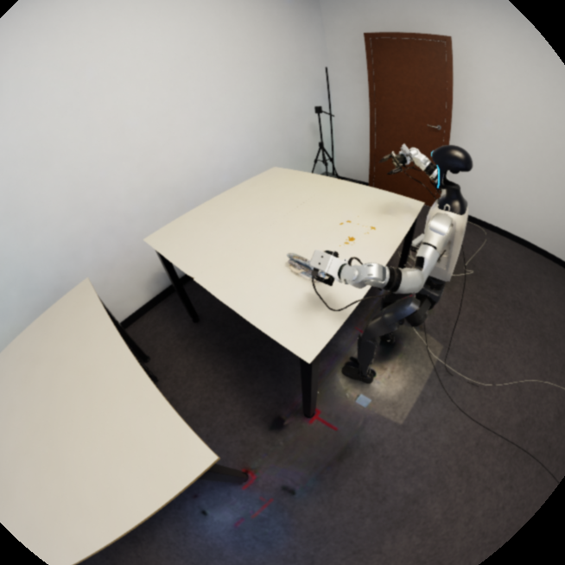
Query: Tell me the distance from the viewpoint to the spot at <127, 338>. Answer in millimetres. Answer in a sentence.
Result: The spot at <127, 338> sits about 1368 mm away.
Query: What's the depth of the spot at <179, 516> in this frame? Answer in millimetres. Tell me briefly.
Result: Looks like 837 mm.
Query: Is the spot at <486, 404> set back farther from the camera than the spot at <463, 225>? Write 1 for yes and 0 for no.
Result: 1
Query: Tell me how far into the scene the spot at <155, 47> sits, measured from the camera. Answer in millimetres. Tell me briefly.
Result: Maybe 993 mm.
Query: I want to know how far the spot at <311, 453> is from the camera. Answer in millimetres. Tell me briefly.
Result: About 1103 mm.
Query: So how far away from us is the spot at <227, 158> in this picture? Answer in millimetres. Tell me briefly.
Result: 1936 mm from the camera.
